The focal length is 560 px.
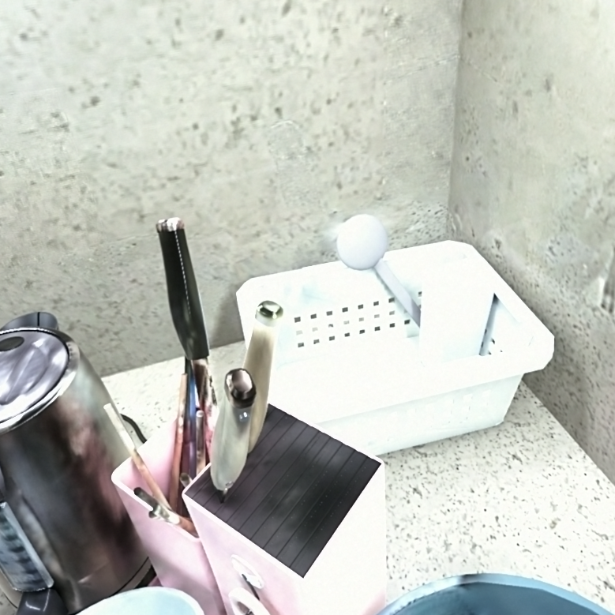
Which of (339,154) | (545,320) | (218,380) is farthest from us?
(218,380)

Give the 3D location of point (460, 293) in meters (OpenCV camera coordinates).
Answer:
(0.173, -0.016, 0.623)

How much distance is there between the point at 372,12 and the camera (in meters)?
0.591

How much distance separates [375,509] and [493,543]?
0.247 meters

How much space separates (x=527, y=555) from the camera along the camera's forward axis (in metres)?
0.538

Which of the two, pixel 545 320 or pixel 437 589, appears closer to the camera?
pixel 437 589

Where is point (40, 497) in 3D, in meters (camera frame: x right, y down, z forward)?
(-0.199, 0.142, 0.435)

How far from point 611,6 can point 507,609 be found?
1.540ft

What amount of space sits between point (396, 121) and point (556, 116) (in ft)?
0.700

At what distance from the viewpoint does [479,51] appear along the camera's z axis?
0.603 m

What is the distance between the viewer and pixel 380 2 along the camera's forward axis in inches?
23.11

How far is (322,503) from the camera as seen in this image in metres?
0.340

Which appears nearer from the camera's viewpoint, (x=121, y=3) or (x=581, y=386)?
(x=121, y=3)

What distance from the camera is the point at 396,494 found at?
0.600 m

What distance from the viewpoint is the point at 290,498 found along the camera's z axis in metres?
0.345

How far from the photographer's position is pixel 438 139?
2.326 ft

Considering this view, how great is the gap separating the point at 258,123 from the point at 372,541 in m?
0.453
